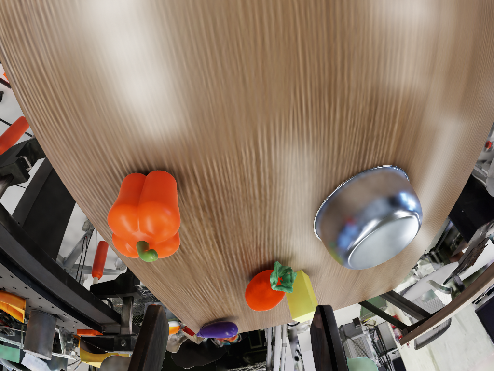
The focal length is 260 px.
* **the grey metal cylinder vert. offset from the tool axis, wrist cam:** 17.1 cm down.
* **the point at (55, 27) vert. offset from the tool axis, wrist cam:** 13.7 cm up.
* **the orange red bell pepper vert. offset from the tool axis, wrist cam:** 2.4 cm up.
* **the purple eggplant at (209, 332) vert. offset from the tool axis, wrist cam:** 29.3 cm down.
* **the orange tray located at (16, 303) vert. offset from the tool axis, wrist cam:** 12.0 cm down.
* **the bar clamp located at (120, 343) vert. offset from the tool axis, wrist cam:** 22.2 cm down.
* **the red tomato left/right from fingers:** 2.7 cm right.
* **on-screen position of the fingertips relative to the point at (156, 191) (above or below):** Below.
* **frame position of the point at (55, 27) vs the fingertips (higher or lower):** Higher.
